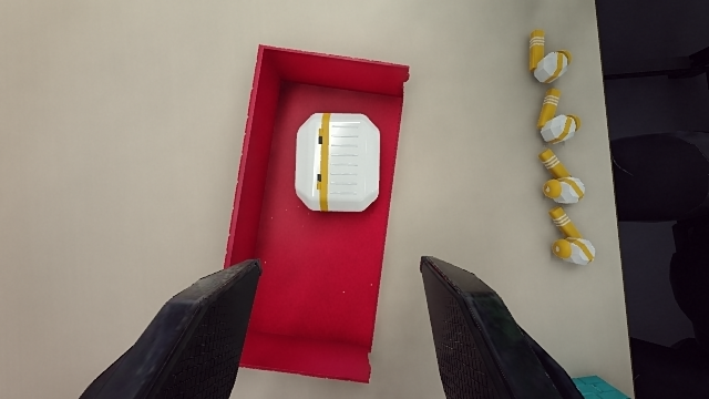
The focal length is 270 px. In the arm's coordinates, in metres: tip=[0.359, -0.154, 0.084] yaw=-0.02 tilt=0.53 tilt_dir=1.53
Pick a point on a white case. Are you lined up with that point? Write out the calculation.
White case: pixel (322, 175)
Spot straight below the gripper: (346, 238)
Error right in the picture ≈ -0.012 m
Error up in the picture ≈ 0.033 m
Picture right, in the arm's axes = (cos(yaw), sin(yaw)) = (cos(-0.02), sin(-0.02)) = (1.000, -0.020)
Picture up, in the arm's axes = (-sin(yaw), cos(yaw)) = (0.020, 1.000)
Move = error right * picture right + error up * picture up = -0.012 * (1.000, -0.020) + 0.033 * (0.020, 1.000) = (-0.011, 0.033) m
Target = tip + move = (0.359, -0.154) + (-0.011, 0.033) = (0.348, -0.121) m
Length of the move = sqrt((-0.011)^2 + 0.033^2) = 0.035 m
Lined up (within 0.02 m)? 0.035 >= 0.02, so no
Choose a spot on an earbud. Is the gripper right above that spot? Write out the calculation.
Earbud: pixel (571, 245)
Spot straight below the gripper: (346, 238)
Error right in the picture ≈ 0.121 m
Error up in the picture ≈ -0.004 m
Picture right, in the arm's axes = (cos(yaw), sin(yaw)) = (cos(-0.02), sin(-0.02)) = (1.000, -0.020)
Picture up, in the arm's axes = (-sin(yaw), cos(yaw)) = (0.020, 1.000)
Move = error right * picture right + error up * picture up = 0.121 * (1.000, -0.020) + (-0.004) * (0.020, 1.000) = (0.121, -0.006) m
Target = tip + move = (0.359, -0.154) + (0.121, -0.006) = (0.480, -0.160) m
Length of the move = sqrt(0.121^2 + (-0.006)^2) = 0.121 m
Lined up (within 0.02 m)? 0.121 >= 0.02, so no
